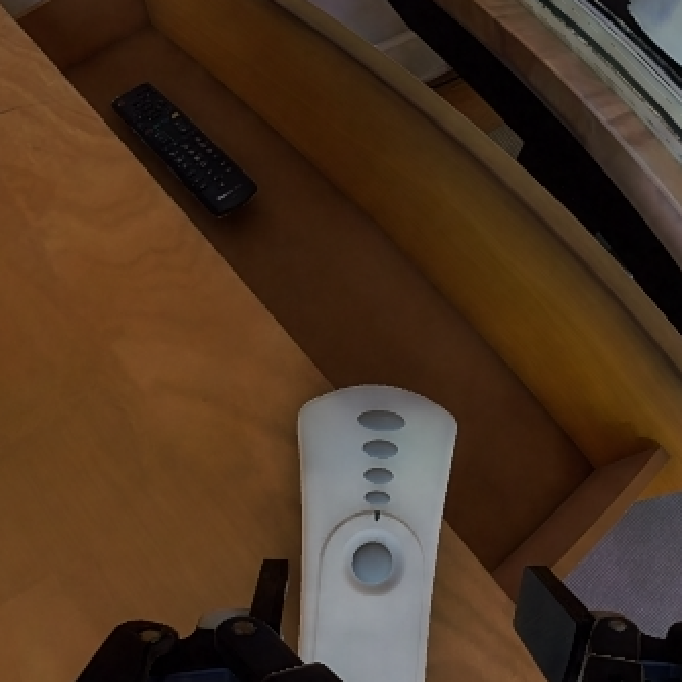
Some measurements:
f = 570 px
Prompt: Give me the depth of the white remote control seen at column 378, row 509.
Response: 0.191 m

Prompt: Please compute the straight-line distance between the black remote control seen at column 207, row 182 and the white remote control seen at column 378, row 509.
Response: 0.397 m

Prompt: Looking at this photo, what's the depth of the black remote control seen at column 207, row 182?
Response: 0.503 m

